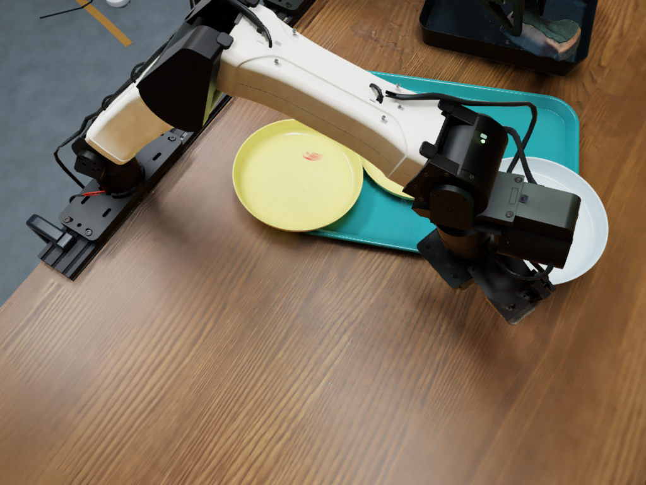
Question: Which is the far one, the point at 252,448 or the sponge located at 549,38?
Answer: The sponge located at 549,38

Question: I need to know which of the point at 161,145 and the point at 25,227 is farther from the camera.
Answer: The point at 25,227

Question: What is the true 3D distance from the sponge located at 549,38 to the point at 616,130?
Answer: 19.2 centimeters

Question: What is the distance between the point at 161,145 and the point at 480,480, measured point to point?
Answer: 62.1 centimeters

Question: nearer the camera? the point at 484,412 or the point at 616,130
Answer: The point at 484,412

Question: In this picture, how far from the camera is the point at 480,480?
Answer: 67.0 centimeters

Question: Give the depth of the point at 244,291 relative to the camera.
Answer: 78.0 centimeters

Question: how far apart the point at 244,291 and the point at 25,227
Answer: 116.5 centimeters

